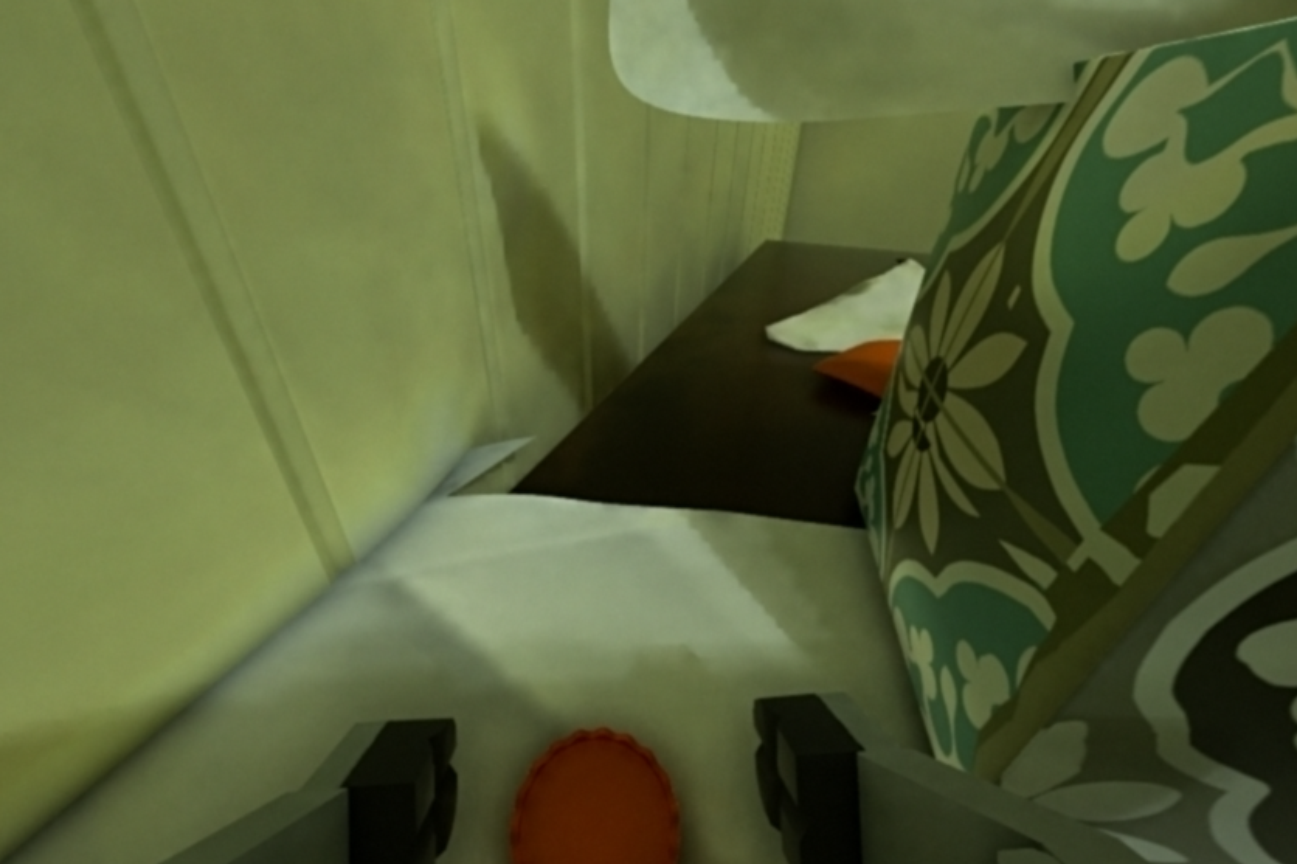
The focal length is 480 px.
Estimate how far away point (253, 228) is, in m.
0.10
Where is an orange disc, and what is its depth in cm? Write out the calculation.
Pixel: (608, 830)
Edge pixels: (510, 838), (679, 838)
Size in pixels = 679 - 510 = 169 px
Physical size ~ 3.1 cm
Distance from the camera = focal length * physical size / size in pixels = 480 * 3.1 / 169 = 8.8 cm
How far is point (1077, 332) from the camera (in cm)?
7.2
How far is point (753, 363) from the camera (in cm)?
29.1
